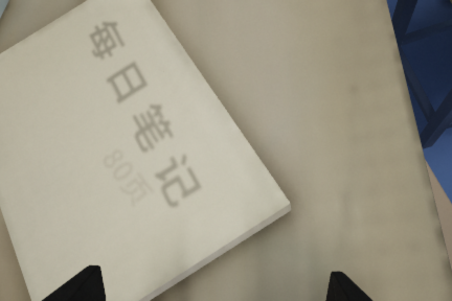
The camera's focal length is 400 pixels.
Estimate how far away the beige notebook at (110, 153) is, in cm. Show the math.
Real size ≈ 13.8 cm
Endpoints: (5, 220), (212, 89)
Size in pixels = √((212 − 5)² + (220 − 89)²) = 245 px
Distance from the camera = focal length × real size / size in pixels = 400 × 13.8 / 245 = 22.5 cm
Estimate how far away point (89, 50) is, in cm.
25.8
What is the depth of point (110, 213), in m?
0.216
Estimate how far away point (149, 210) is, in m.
0.213
